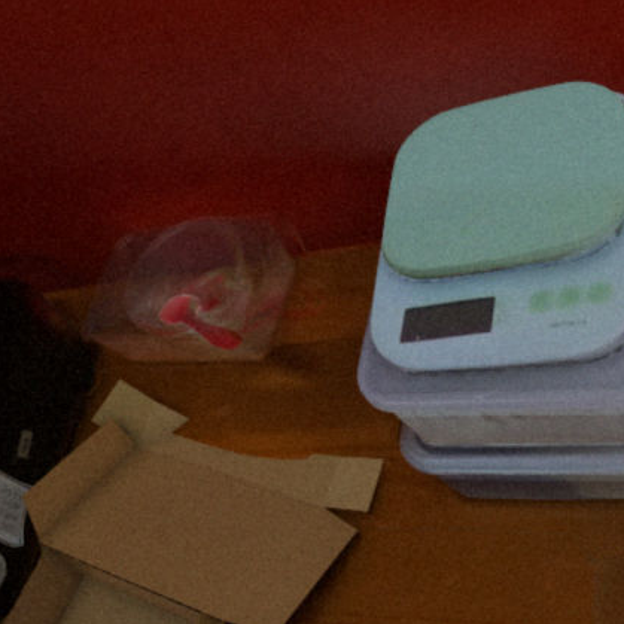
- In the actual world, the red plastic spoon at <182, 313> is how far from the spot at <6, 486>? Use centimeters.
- 19.5 centimeters.
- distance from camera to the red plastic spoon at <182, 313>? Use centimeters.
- 81.7 centimeters.
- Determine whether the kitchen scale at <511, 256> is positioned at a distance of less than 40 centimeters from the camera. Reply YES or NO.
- NO.
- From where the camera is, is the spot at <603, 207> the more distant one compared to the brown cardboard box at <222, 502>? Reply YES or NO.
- NO.
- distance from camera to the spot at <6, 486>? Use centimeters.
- 81.6 centimeters.
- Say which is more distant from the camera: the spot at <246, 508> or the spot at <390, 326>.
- The spot at <246, 508>.
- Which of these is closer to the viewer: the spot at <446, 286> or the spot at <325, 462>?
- The spot at <446, 286>.
